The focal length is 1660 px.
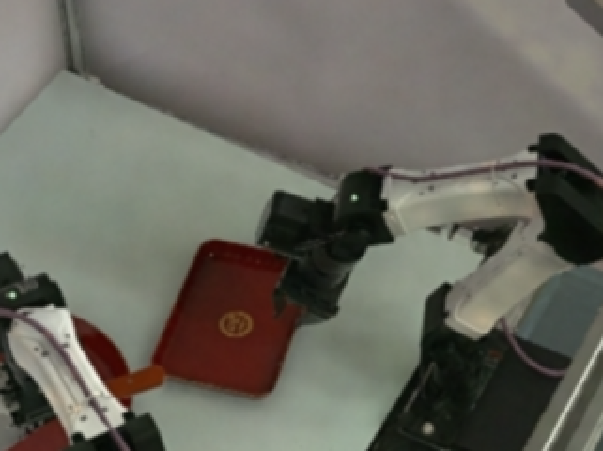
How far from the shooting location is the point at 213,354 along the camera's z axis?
2.161 metres

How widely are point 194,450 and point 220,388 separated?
8.7cm

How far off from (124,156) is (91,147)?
0.176 feet

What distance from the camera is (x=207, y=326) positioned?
2192 mm

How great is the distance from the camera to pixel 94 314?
7.250 ft

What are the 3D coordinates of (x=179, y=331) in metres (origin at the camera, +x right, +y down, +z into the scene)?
(-0.161, 0.140, 2.186)

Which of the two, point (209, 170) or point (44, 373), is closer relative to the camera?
point (44, 373)

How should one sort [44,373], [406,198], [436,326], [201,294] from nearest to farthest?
[44,373]
[406,198]
[436,326]
[201,294]

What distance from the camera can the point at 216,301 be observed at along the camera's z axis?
7.285 ft

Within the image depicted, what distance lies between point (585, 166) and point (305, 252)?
1.106ft

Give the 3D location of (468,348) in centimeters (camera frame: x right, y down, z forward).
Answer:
(20.3, 15.0, 200.7)

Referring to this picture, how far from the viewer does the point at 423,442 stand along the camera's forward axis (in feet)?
6.775

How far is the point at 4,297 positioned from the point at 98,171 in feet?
2.358

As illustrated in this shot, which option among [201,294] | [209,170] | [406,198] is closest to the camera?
[406,198]

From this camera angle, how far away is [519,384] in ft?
6.911

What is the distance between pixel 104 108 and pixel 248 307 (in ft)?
1.458

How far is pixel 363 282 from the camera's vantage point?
88.46 inches

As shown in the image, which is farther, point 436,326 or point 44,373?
point 436,326

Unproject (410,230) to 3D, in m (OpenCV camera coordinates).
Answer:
(0.123, 0.005, 1.868)

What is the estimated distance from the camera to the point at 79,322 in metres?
2.164

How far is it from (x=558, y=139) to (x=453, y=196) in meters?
0.131

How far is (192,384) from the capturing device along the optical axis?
2.116 meters

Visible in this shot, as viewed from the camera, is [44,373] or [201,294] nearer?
[44,373]
